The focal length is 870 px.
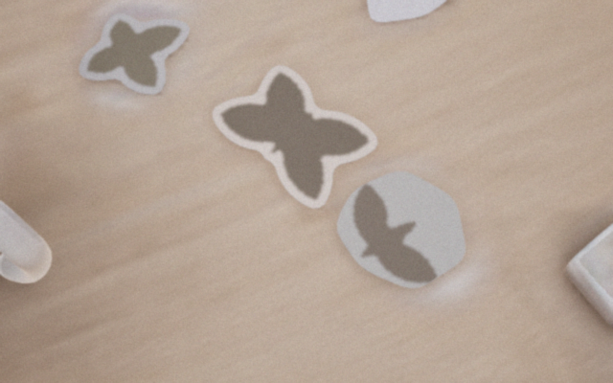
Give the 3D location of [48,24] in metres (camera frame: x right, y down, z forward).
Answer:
(-0.125, -0.081, 0.421)

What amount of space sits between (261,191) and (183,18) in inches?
3.89

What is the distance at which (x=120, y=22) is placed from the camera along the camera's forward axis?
418 millimetres

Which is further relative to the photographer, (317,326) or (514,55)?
(514,55)

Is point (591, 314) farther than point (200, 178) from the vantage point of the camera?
No

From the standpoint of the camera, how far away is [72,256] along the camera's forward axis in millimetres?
377

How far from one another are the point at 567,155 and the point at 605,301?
0.242 ft

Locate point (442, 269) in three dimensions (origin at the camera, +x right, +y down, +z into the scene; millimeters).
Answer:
(58, 33, 371)

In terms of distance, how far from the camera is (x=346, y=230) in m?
0.378

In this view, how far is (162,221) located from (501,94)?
167mm

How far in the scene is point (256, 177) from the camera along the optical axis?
390mm

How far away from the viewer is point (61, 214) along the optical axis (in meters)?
0.384

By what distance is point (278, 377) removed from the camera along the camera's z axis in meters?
0.357

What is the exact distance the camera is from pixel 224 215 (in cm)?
38.4

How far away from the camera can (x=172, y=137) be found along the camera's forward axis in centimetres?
39.8

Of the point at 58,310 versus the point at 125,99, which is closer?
the point at 58,310

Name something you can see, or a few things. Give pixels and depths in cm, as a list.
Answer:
- dark grey sticker (287, 100): 40.2 cm
- grey green sticker (143, 43): 41.4 cm

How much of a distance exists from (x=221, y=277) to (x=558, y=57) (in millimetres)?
190
